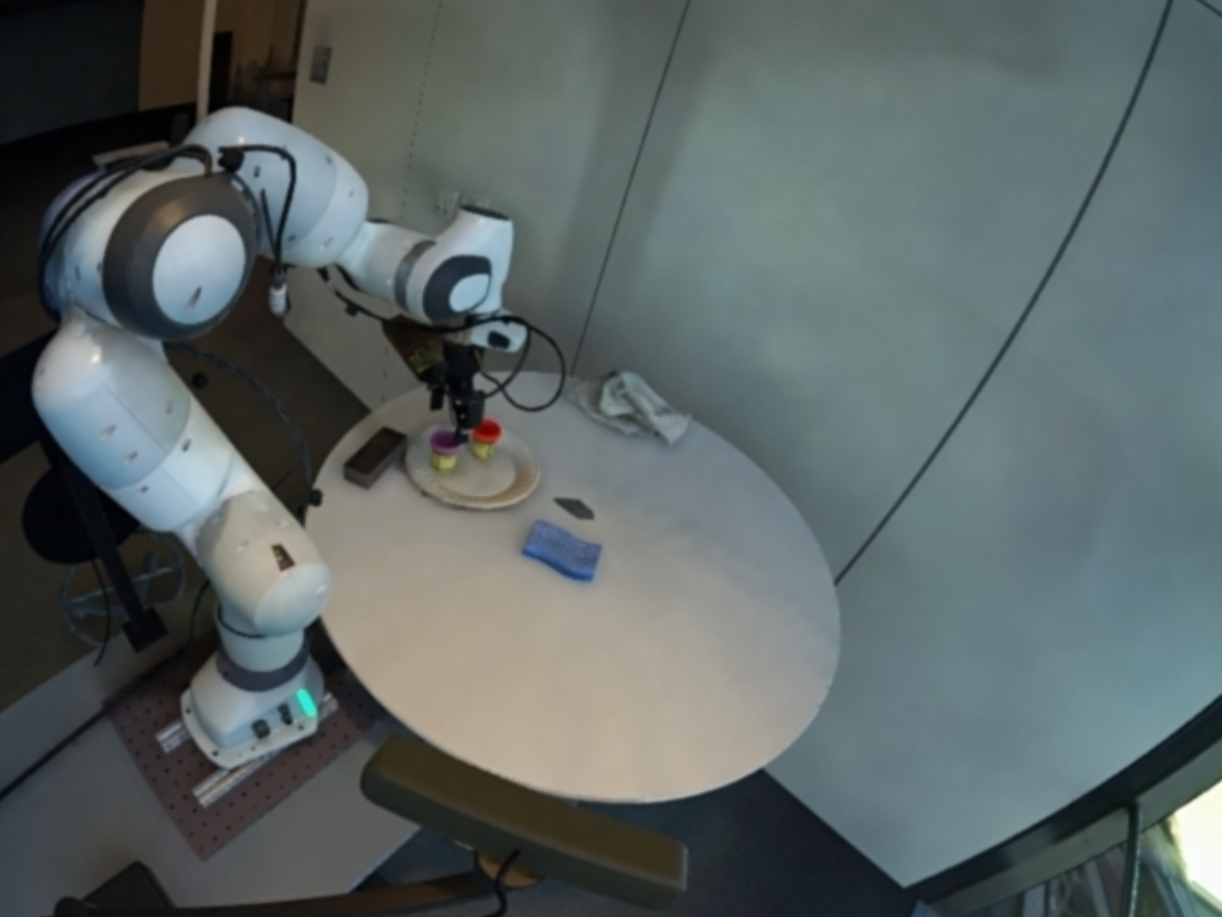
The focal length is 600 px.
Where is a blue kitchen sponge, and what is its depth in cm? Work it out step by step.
Location: (573, 559)
Edges: (528, 537), (596, 565)
Apparent size = √((596 - 528)² + (565 - 537)²) = 74 px
Real size ≈ 10.8 cm
Depth = focal length × real size / apparent size = 600 × 10.8 / 74 = 87.6 cm
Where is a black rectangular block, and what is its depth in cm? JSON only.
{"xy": [374, 449], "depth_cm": 92.1}
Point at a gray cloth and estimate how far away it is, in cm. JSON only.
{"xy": [633, 398], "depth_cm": 116.7}
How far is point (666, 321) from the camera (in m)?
1.491
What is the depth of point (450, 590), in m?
0.805
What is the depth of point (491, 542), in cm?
88.6
